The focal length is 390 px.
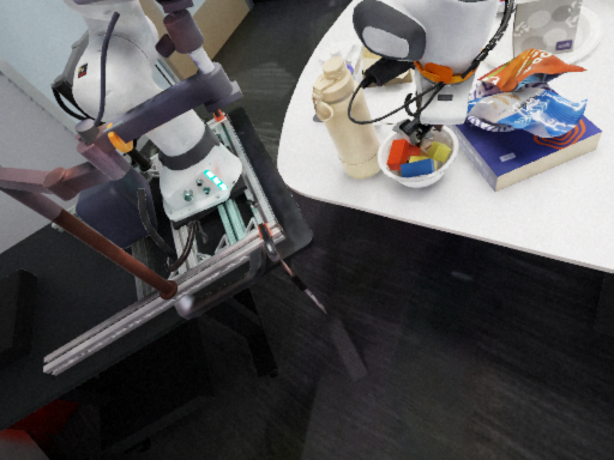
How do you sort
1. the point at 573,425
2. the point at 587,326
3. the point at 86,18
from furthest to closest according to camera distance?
the point at 587,326 > the point at 573,425 > the point at 86,18

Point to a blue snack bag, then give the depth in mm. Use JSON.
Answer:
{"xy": [522, 107], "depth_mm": 681}

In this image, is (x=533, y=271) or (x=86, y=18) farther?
(x=533, y=271)

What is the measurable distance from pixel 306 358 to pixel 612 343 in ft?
3.279

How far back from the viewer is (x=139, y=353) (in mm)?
1563

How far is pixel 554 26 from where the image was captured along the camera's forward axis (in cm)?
79.6

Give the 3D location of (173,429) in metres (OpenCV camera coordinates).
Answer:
(-0.538, 0.803, 1.560)

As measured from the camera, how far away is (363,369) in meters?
1.408

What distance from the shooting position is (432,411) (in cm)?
126.0

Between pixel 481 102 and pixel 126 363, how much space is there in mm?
1554

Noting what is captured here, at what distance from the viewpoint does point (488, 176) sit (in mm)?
726

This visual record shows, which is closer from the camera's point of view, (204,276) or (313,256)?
(204,276)

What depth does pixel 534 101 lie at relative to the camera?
67.1cm

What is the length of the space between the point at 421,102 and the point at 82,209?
74.9 cm

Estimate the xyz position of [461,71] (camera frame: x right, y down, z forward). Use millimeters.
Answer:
(211, -217, 530)

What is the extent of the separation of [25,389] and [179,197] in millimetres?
560

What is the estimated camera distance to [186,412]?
1.439m

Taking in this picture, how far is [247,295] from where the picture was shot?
164.2cm
